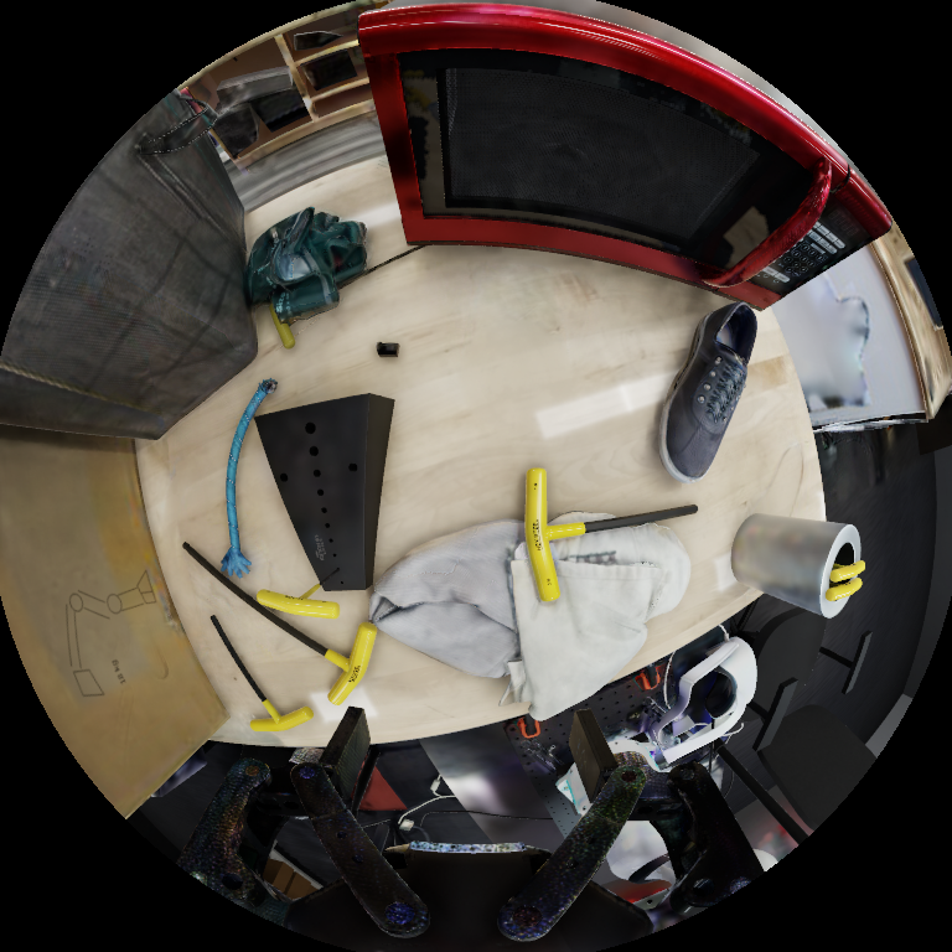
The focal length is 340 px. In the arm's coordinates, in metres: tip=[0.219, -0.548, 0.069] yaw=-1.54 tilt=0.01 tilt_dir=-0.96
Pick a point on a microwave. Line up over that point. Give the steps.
Microwave: at (541, 119)
Spot straight below the gripper: (471, 595)
Error right in the image: about 0.050 m
Error up in the image: about 0.364 m
Image right, in the arm's axes = (cos(yaw), sin(yaw)) = (cos(-1.54), sin(-1.54)) = (0.031, -1.000)
Image up, in the arm's axes = (-sin(yaw), cos(yaw)) = (1.000, 0.031)
Move = error right * image right + error up * image up = 0.050 * (0.031, -1.000) + 0.364 * (1.000, 0.031) = (0.366, -0.039) m
New position = tip + move = (0.219, -0.548) + (0.366, -0.039) = (0.585, -0.587) m
Length of the move = sqrt(0.366^2 + (-0.039)^2) = 0.368 m
Lined up already (within 0.02 m)? 0.368 >= 0.02, so no
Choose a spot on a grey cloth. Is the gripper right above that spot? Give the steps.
Grey cloth: at (469, 594)
Spot straight below the gripper: (471, 595)
Error right in the image: about -0.002 m
Error up in the image: about 0.000 m
Image right, in the arm's axes = (cos(yaw), sin(yaw)) = (cos(-1.54), sin(-1.54)) = (0.031, -1.000)
Image up, in the arm's axes = (-sin(yaw), cos(yaw)) = (1.000, 0.031)
Move = error right * image right + error up * image up = -0.002 * (0.031, -1.000) + 0.000 * (1.000, 0.031) = (0.000, 0.002) m
New position = tip + move = (0.219, -0.548) + (0.000, 0.002) = (0.219, -0.546) m
Length of the move = sqrt(0.000^2 + 0.002^2) = 0.002 m
Lined up (within 0.02 m)? 0.002 < 0.02, so yes
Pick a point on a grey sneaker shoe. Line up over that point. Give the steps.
Grey sneaker shoe: at (698, 412)
Spot straight below the gripper: (471, 595)
Error right in the image: about 0.233 m
Error up in the image: about 0.170 m
Image right, in the arm's axes = (cos(yaw), sin(yaw)) = (cos(-1.54), sin(-1.54)) = (0.031, -1.000)
Image up, in the arm's axes = (-sin(yaw), cos(yaw)) = (1.000, 0.031)
Move = error right * image right + error up * image up = 0.233 * (0.031, -1.000) + 0.170 * (1.000, 0.031) = (0.177, -0.228) m
New position = tip + move = (0.219, -0.548) + (0.177, -0.228) = (0.396, -0.776) m
Length of the move = sqrt(0.177^2 + (-0.228)^2) = 0.289 m
Lined up already (within 0.02 m)? 0.289 >= 0.02, so no
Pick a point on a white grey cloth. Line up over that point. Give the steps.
White grey cloth: at (620, 586)
Spot straight below the gripper: (471, 595)
Error right in the image: about 0.147 m
Error up in the image: about -0.005 m (as if seen from straight overhead; perspective puts the point's pixel above the landing spot)
Image right, in the arm's axes = (cos(yaw), sin(yaw)) = (cos(-1.54), sin(-1.54)) = (0.031, -1.000)
Image up, in the arm's axes = (-sin(yaw), cos(yaw)) = (1.000, 0.031)
Move = error right * image right + error up * image up = 0.147 * (0.031, -1.000) + (-0.005) * (1.000, 0.031) = (0.000, -0.147) m
New position = tip + move = (0.219, -0.548) + (0.000, -0.147) = (0.219, -0.695) m
Length of the move = sqrt(0.000^2 + (-0.147)^2) = 0.147 m
Lined up already (within 0.02 m)? 0.147 >= 0.02, so no
